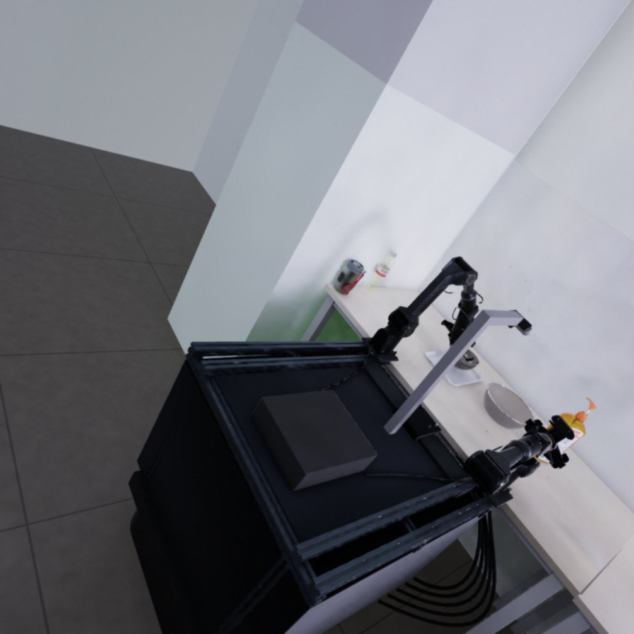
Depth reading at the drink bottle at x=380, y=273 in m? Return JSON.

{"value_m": 2.20}

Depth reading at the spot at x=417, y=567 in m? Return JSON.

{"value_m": 1.57}

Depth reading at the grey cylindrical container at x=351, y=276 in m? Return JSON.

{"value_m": 2.04}

